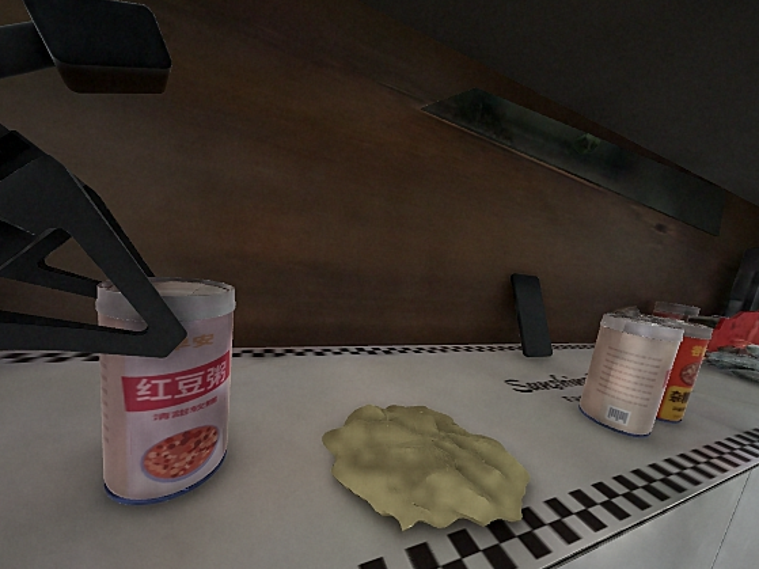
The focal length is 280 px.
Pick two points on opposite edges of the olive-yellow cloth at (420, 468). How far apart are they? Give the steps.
True size ~ 14.1 cm
Edges: (331, 468), (525, 468)
Apparent size = 525 - 331 = 194 px
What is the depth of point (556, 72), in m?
0.431
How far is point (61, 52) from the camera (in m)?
0.108
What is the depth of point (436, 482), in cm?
17.9
